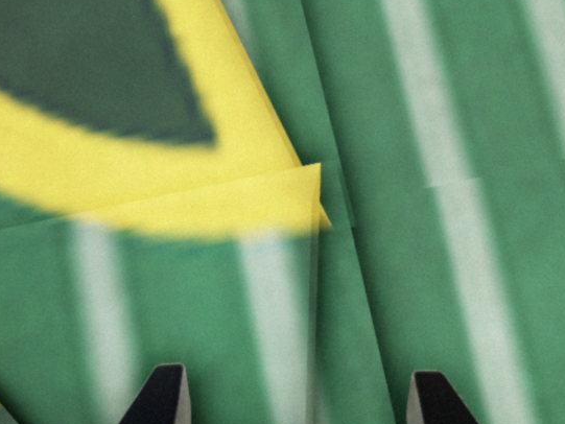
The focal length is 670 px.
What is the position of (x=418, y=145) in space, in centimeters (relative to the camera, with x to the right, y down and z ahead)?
(2.4, -1.2, 12.0)

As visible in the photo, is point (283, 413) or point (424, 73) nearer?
point (283, 413)

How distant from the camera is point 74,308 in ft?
0.344

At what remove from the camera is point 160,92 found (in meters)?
0.112

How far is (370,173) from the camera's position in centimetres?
11.9

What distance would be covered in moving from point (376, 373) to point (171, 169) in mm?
47

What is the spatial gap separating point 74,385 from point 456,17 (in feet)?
0.301

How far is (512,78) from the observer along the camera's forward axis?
4.77 inches

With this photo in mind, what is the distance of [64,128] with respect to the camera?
0.112 metres

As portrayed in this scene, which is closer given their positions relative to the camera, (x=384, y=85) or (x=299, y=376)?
(x=299, y=376)

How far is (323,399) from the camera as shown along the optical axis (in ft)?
0.345

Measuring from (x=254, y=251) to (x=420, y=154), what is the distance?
37 millimetres

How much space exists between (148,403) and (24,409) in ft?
0.097

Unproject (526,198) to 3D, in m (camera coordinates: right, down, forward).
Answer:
(0.043, -0.002, 0.118)

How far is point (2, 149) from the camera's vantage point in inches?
4.42

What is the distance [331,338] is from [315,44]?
0.176 ft

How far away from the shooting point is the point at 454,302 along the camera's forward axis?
0.116 meters

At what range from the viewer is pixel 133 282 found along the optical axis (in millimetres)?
105

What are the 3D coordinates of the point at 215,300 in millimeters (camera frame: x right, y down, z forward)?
(-10, 14, 104)

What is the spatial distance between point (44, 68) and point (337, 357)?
6.9cm
